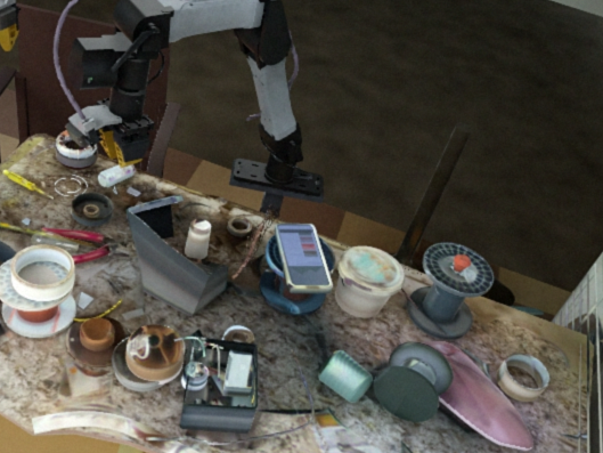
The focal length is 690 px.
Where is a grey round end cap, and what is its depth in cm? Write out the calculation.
Location: (92, 210)
Edge pixels: (70, 209), (112, 209)
Span in pixels = 112 - 70 = 42 px
Real span ≈ 8.5 cm
Distance from the camera = focal length · real span / span in pixels = 690 · 8.5 / 42 = 139.6 cm
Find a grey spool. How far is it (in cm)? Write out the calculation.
Location: (413, 395)
Edge pixels: (395, 415), (431, 346)
Span in pixels = √((431 - 395)² + (415 - 346)²) = 78 px
Real span ≈ 13.2 cm
Distance from the camera = focal length · real span / span in pixels = 690 · 13.2 / 78 = 116.8 cm
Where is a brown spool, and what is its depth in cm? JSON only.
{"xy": [92, 353], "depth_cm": 114.5}
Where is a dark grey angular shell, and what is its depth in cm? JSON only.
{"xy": [169, 283], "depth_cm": 122.4}
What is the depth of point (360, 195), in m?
2.894
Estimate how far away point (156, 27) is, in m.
1.043
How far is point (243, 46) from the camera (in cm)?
125.3
